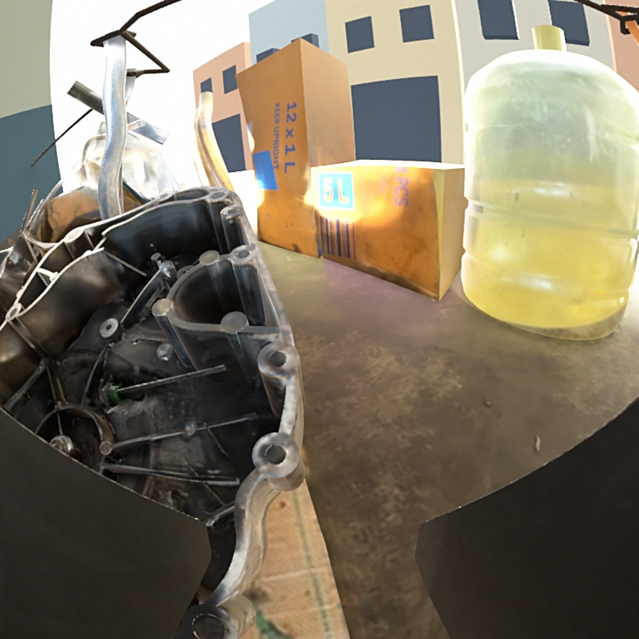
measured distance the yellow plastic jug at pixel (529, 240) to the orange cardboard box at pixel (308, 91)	0.562 m
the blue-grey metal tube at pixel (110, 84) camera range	0.449 m
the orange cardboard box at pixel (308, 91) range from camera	0.599 m
